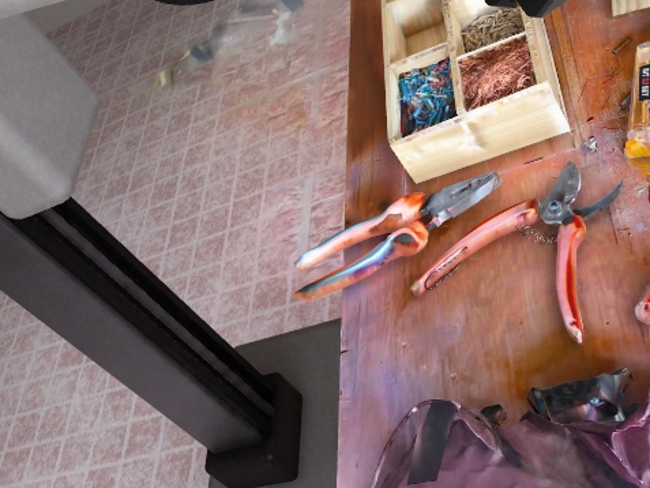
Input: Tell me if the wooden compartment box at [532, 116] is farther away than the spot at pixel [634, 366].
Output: Yes
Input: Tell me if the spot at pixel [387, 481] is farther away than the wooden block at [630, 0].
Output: No
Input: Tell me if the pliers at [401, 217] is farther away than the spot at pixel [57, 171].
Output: No
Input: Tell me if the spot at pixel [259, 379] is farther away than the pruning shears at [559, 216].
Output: Yes
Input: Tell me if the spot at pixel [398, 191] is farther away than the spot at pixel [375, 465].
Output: Yes
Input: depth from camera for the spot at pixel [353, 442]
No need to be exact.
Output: The spot at pixel [353, 442] appears at a camera distance of 24 inches.
